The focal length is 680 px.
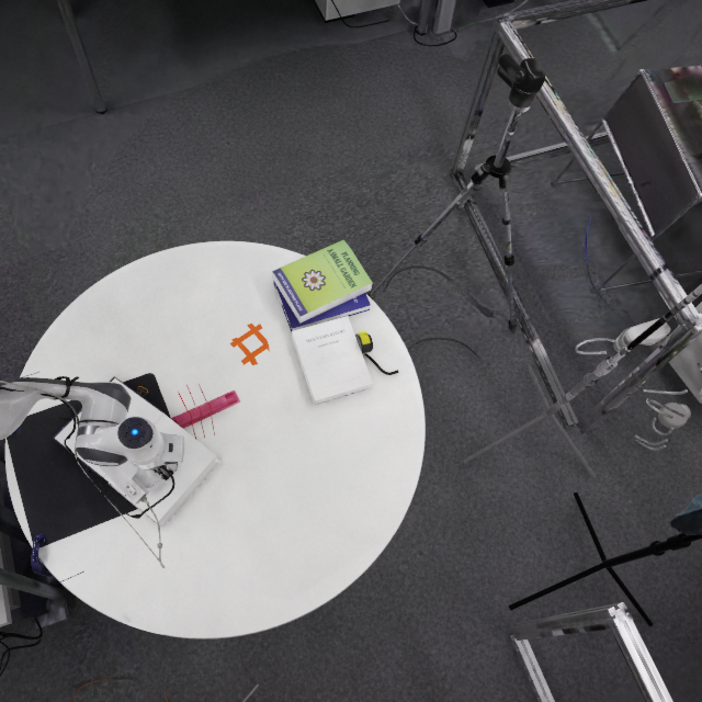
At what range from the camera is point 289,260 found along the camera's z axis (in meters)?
2.21

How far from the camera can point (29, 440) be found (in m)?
1.91

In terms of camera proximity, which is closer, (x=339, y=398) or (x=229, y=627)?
(x=229, y=627)

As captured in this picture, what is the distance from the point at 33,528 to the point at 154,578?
35.2 cm

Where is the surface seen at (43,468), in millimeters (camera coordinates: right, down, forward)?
(-845, 324, 1876)

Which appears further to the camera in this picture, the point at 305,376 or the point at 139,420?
the point at 305,376

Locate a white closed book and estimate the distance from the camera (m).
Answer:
(320, 362), 2.029 m

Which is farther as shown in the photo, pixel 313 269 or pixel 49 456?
pixel 313 269

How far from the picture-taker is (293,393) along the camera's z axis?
2.02 metres

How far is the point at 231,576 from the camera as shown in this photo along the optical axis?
1798 mm

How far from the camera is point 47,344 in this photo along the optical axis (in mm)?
2030

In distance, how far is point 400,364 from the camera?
6.850 ft

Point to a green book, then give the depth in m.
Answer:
(325,274), 2.104 m

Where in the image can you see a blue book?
(353, 304)

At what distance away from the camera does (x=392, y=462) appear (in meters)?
1.96

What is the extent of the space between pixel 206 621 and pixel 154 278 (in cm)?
103.6

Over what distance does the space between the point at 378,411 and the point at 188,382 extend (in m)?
0.57

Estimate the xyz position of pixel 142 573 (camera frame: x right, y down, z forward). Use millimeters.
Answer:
(-546, 580, 1785)

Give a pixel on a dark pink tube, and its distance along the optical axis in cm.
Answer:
[208, 409], 195.8 cm

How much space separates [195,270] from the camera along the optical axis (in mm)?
2172

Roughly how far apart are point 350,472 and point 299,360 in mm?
370
